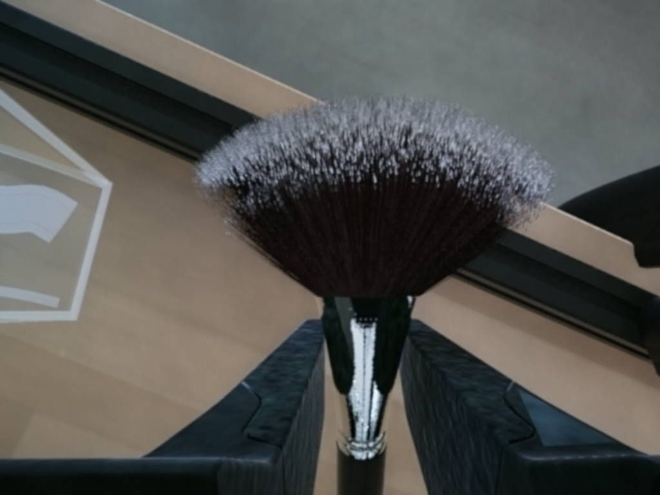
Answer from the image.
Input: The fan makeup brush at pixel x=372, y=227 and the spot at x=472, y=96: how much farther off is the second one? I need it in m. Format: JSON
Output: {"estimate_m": 0.946}
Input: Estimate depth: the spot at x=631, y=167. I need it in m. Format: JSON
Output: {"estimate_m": 1.057}
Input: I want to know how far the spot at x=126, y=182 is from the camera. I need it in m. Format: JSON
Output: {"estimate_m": 0.168}
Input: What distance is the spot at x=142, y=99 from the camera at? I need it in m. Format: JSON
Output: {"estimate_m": 0.157}
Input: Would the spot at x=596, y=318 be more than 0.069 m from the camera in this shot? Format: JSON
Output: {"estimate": true}
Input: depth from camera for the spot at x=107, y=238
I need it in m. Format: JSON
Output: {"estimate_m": 0.165}
